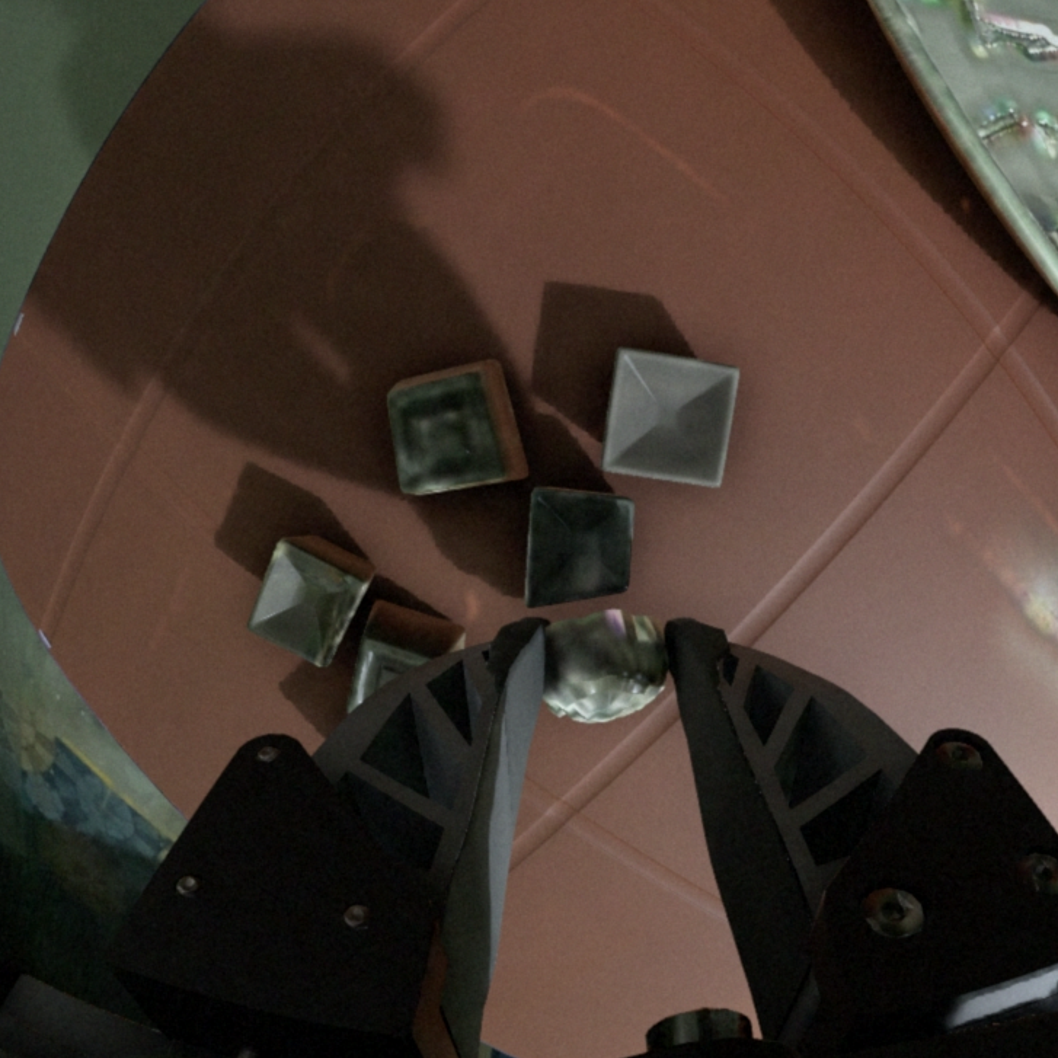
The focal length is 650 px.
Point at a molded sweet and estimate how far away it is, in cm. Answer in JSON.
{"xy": [671, 441], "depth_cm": 12.4}
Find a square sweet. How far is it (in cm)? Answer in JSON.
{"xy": [585, 542], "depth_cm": 12.9}
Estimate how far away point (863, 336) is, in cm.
13.1
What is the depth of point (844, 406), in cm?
13.5
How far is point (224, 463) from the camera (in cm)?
13.3
